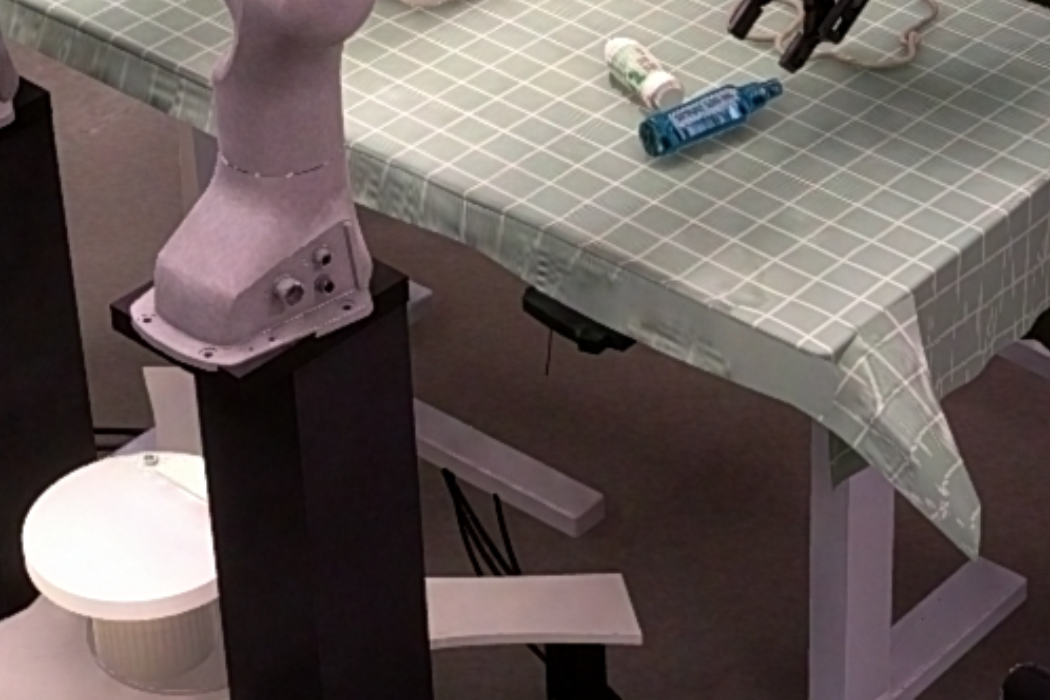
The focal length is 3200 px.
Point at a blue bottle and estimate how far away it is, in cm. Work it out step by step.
Position in the image: (698, 125)
Endpoints: (641, 143), (764, 90)
Size in the image = sqrt((764 - 641)^2 + (143 - 90)^2) = 134 px
Actual size ≈ 13.5 cm
Distance from the camera = focal length * actual size / size in the image = 3200 * 13.5 / 134 = 322.4 cm
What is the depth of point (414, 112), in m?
3.128
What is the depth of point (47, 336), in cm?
328.1
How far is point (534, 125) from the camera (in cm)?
309.8
